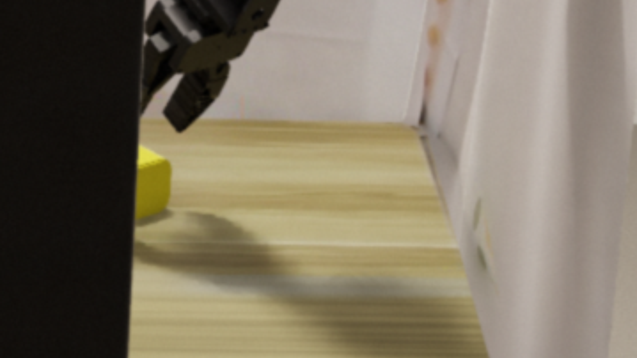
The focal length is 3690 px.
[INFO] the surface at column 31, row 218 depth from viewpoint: 2.61 m
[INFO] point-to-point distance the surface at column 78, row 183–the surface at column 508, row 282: 0.77 m
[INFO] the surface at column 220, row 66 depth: 3.29 m
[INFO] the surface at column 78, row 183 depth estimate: 2.60 m
